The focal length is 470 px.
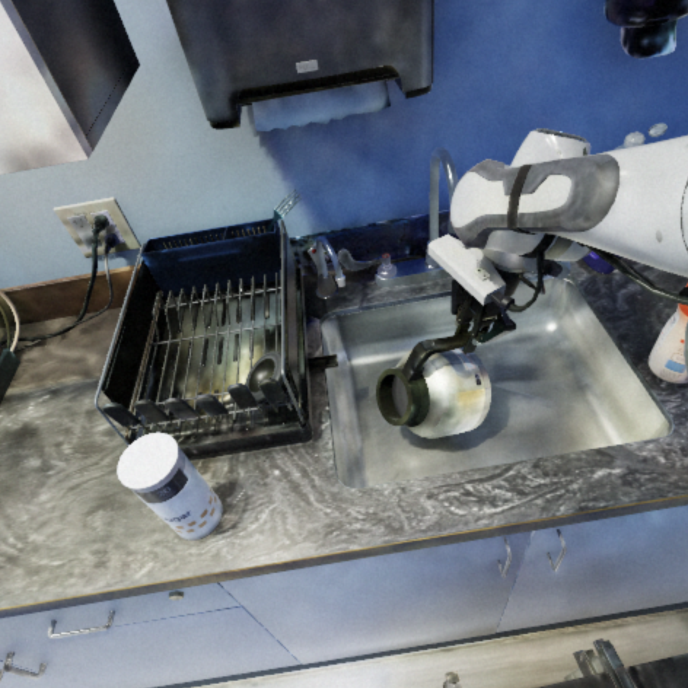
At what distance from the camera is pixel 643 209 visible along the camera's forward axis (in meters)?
0.338

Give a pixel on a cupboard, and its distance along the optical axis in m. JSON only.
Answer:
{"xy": [213, 645], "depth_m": 0.980}

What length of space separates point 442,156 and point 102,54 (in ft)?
1.617

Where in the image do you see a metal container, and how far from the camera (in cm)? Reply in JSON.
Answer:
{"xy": [458, 400], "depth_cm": 78.8}

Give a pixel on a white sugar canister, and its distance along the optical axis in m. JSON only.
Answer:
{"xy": [153, 477], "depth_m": 0.570}

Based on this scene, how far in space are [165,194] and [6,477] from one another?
569 millimetres

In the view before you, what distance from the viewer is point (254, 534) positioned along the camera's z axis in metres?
0.689

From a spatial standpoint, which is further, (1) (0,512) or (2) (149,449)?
(1) (0,512)

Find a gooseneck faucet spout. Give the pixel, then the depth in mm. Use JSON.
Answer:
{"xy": [438, 152], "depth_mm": 759}

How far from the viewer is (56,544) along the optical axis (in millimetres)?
720

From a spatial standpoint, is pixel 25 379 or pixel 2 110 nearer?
pixel 2 110

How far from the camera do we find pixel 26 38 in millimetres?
443

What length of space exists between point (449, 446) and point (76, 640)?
766mm

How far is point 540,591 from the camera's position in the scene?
37.45 inches

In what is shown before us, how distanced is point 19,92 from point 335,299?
63.2 centimetres

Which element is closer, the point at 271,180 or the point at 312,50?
the point at 312,50

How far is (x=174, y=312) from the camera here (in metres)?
1.009

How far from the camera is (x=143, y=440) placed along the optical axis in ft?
1.990

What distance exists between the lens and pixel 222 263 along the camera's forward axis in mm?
914

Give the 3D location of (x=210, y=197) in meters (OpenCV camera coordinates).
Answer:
(-0.258, -0.284, 0.909)

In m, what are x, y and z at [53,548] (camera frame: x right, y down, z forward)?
(-0.437, 0.307, 0.716)
